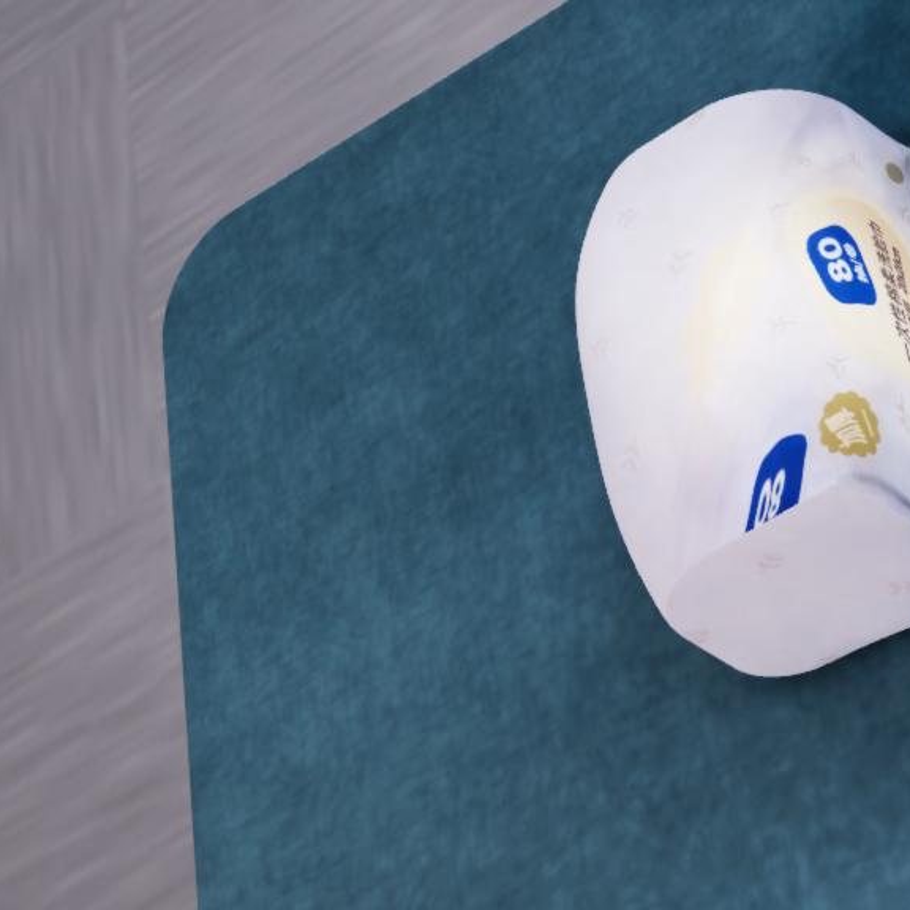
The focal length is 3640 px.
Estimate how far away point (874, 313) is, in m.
1.320
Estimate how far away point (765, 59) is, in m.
1.502
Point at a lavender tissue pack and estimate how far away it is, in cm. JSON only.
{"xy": [811, 275], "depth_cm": 131.5}
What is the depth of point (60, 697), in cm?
284.0
